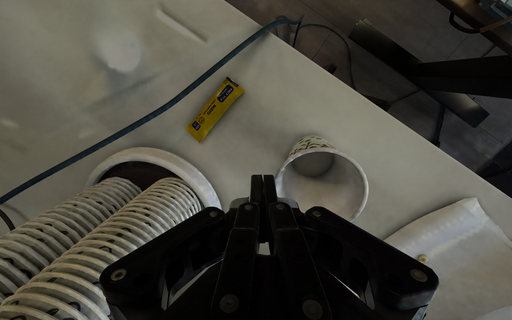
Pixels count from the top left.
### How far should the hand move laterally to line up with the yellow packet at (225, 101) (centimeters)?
left 4.6

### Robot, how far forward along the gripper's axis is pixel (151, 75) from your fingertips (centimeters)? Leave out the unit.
20.3

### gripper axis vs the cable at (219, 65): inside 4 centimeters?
nope

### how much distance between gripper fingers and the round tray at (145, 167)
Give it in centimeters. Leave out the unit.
24.7

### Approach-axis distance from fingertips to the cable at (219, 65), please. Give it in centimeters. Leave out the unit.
13.1

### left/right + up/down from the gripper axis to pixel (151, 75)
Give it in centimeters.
left 15.0, up 5.9

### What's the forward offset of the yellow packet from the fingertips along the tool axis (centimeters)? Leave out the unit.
17.6

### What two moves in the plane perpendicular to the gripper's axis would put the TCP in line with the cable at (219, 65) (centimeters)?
left 4.4, up 7.5

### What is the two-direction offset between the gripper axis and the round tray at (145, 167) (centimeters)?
left 16.8, down 6.7

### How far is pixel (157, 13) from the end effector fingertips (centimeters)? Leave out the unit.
27.8

